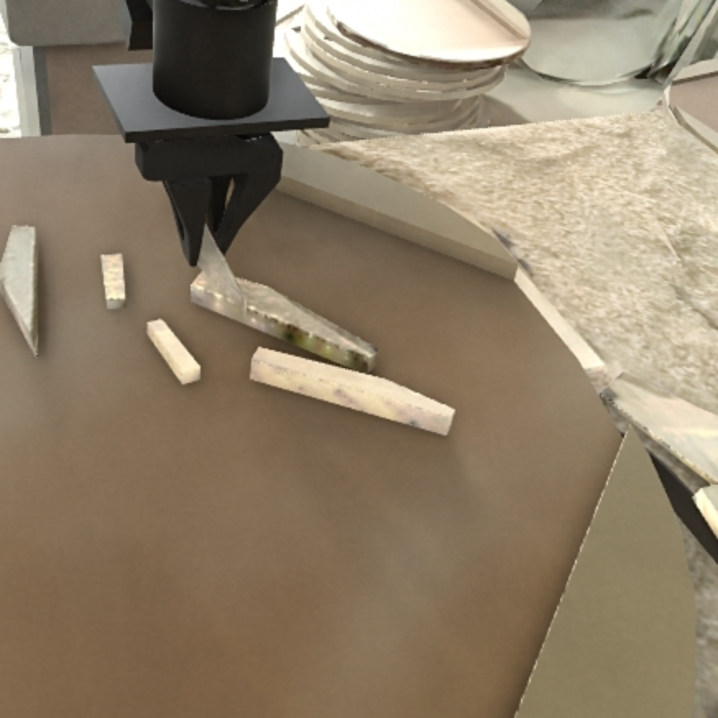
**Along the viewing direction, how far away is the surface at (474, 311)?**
627mm

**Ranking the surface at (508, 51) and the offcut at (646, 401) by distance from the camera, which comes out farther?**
the surface at (508, 51)

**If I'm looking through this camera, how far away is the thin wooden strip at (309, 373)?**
541mm

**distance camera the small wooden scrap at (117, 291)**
585mm

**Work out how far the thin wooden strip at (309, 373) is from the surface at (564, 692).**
217mm

